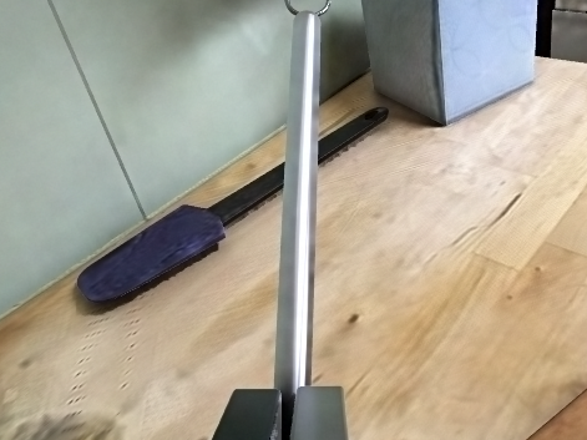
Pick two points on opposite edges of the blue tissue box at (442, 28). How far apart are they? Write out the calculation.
Actual size ≈ 15.4 cm
Edges: (365, 30), (535, 27)
Size in the image = sqrt((535 - 365)^2 + (30 - 27)^2) = 170 px
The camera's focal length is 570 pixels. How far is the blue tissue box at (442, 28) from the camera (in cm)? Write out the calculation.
Distance = focal length * actual size / size in the image = 570 * 15.4 / 170 = 51.6 cm
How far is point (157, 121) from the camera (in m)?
0.455
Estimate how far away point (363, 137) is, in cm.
51.1
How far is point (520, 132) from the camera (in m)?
0.474
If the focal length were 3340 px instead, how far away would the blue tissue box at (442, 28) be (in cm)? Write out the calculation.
Distance = focal length * actual size / size in the image = 3340 * 15.4 / 170 = 302.6 cm
